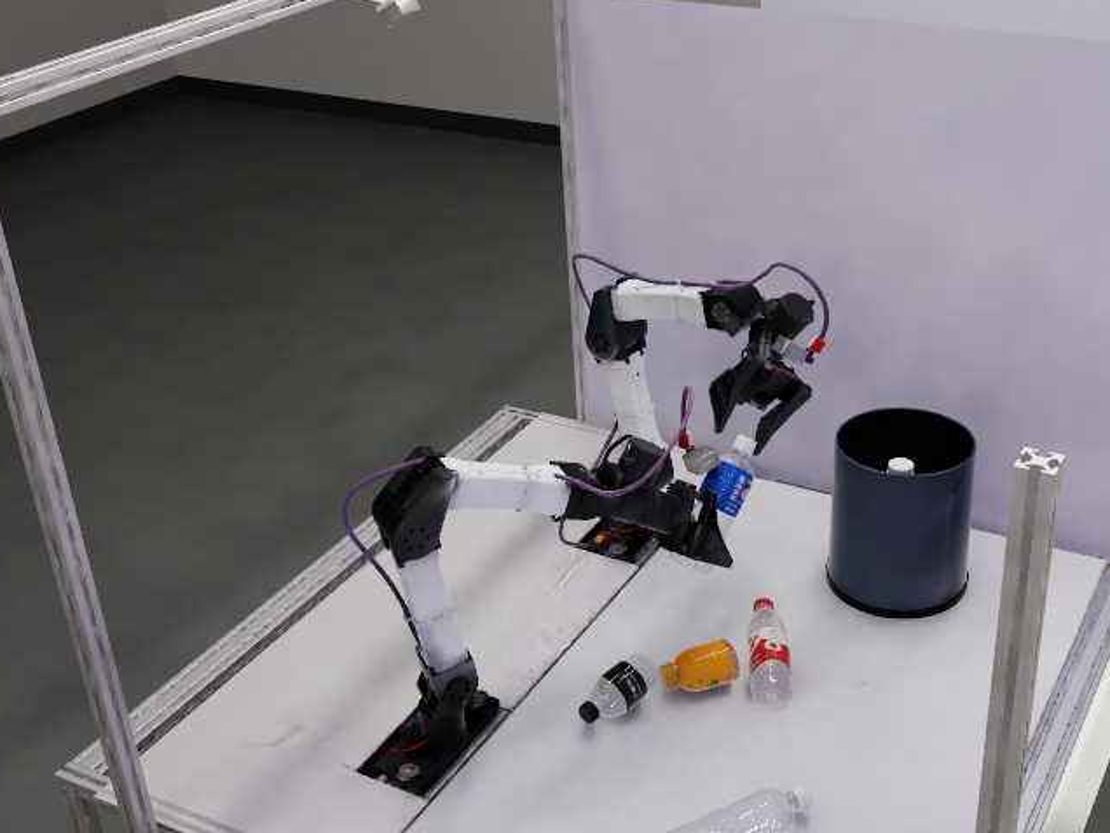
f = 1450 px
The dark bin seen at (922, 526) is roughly 22 centimeters across.
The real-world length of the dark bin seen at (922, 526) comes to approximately 35 centimeters.
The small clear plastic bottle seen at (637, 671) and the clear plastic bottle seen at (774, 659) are 20 centimeters apart.
